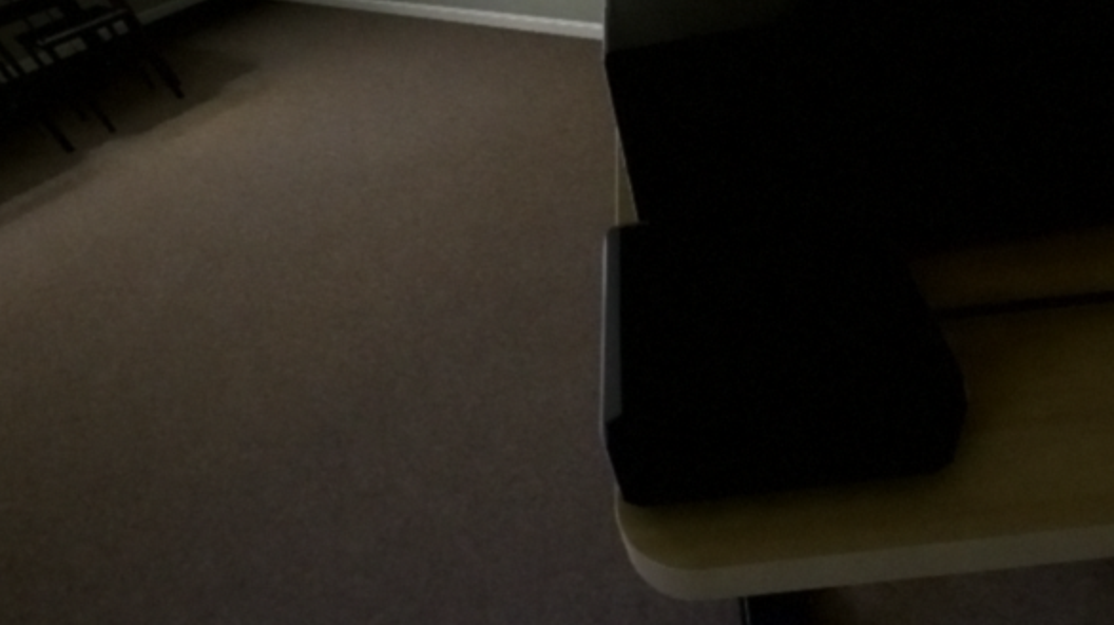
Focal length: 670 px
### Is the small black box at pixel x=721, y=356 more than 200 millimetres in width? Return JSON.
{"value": false}

